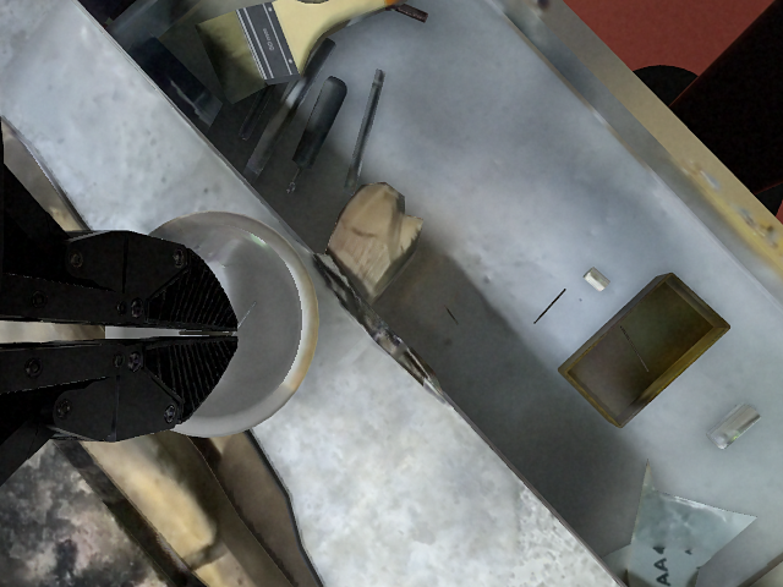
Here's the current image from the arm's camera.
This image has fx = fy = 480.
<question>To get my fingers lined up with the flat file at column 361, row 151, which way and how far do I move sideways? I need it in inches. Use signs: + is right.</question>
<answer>0.7</answer>
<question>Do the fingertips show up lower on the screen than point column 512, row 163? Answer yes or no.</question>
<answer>yes</answer>
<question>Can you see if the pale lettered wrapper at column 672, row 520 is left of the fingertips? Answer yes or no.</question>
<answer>no</answer>
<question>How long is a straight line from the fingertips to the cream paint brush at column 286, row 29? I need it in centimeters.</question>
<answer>37.2</answer>
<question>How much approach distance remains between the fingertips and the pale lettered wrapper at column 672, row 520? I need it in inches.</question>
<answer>10.3</answer>
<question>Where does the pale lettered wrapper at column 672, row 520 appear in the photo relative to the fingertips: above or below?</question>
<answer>below</answer>
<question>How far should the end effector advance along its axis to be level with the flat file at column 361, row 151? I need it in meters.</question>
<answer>0.259</answer>
